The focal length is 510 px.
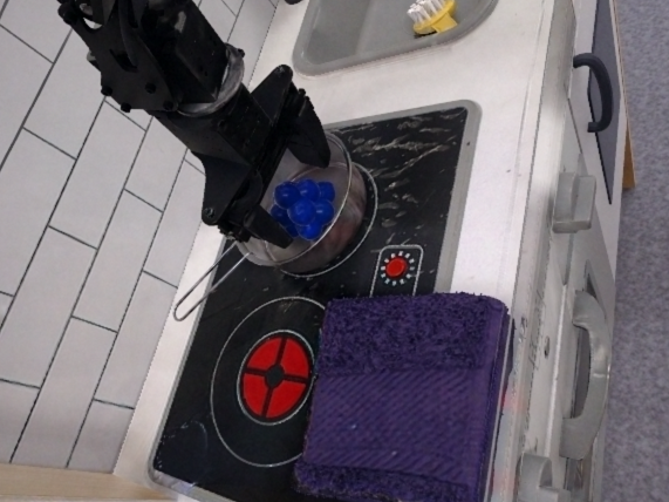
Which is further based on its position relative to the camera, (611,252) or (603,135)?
(611,252)

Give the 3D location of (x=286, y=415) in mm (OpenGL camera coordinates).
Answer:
(-29, -100, -301)

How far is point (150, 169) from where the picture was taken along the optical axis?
0.397m

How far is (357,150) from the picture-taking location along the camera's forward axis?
14.39 inches

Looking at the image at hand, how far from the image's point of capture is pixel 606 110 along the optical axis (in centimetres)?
42.0

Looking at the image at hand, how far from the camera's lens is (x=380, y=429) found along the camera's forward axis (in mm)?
252

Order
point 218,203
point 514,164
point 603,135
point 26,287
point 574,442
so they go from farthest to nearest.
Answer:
point 603,135
point 574,442
point 26,287
point 514,164
point 218,203

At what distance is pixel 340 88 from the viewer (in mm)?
412

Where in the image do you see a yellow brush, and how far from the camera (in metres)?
[428, 18], 0.461 metres

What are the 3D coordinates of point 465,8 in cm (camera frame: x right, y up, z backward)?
(12.0, 21.9, -47.0)

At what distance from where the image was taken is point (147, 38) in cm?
21.0

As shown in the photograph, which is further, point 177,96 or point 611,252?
point 611,252

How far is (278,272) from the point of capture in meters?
0.356

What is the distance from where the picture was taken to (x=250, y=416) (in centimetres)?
31.5

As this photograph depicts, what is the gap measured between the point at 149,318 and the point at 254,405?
0.420 ft

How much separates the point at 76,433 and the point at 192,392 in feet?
0.270

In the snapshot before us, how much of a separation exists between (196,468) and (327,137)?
0.760ft

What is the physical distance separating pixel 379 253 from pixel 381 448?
0.119m
